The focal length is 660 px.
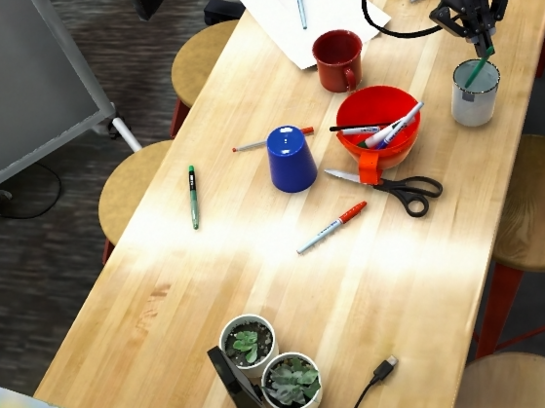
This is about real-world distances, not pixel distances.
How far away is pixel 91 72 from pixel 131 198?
736mm

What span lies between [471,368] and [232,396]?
60.7cm

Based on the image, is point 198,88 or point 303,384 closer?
point 303,384

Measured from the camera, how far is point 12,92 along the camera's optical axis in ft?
6.669

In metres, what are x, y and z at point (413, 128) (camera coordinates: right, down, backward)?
(0.237, -0.128, -1.106)

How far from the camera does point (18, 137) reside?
2.157 metres

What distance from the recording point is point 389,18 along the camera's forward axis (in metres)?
1.265

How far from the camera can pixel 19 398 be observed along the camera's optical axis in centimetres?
84.5

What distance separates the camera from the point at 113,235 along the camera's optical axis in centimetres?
153.9

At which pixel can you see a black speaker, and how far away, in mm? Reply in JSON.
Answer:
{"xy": [227, 372], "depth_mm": 798}

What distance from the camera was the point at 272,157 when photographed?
1.064 meters

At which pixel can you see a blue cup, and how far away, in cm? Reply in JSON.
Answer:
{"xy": [285, 142], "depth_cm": 106.4}

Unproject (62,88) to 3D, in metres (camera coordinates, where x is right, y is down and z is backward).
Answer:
(-0.674, -0.373, -2.128)

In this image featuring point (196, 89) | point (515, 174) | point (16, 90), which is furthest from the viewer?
point (16, 90)

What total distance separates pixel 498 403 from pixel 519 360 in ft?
0.297

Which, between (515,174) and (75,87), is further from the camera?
(75,87)

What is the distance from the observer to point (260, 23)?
135.2 centimetres

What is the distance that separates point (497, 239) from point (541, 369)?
0.905ft

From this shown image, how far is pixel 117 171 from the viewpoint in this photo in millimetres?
1637

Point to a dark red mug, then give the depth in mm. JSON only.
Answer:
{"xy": [345, 50], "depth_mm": 1224}
